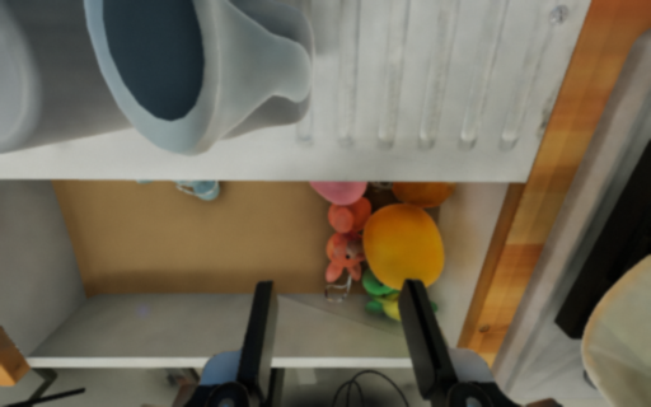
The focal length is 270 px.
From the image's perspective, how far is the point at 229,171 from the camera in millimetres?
129

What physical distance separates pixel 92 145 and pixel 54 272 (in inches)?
7.14

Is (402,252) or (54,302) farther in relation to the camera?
(54,302)

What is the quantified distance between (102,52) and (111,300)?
32.6cm

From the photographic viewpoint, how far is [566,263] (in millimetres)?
136

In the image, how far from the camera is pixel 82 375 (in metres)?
1.127

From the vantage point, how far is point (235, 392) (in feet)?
0.257

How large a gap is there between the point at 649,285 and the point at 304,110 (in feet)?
0.444

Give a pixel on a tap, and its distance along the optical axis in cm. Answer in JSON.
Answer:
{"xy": [197, 87], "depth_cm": 3.4}

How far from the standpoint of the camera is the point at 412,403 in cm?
121.3

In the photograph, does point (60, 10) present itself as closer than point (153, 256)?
Yes

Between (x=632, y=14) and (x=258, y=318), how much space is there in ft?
0.585

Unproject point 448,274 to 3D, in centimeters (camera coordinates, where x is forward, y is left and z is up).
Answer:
(21.9, -9.8, -5.6)

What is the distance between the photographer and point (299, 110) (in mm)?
66

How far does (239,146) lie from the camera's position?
0.124 metres

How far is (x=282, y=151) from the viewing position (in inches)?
4.92

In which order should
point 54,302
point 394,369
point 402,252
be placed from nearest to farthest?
1. point 402,252
2. point 54,302
3. point 394,369

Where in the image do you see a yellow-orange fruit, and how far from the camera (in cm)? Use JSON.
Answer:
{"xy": [393, 251], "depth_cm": 18.8}

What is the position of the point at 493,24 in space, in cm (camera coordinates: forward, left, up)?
(10.6, -6.5, 6.9)
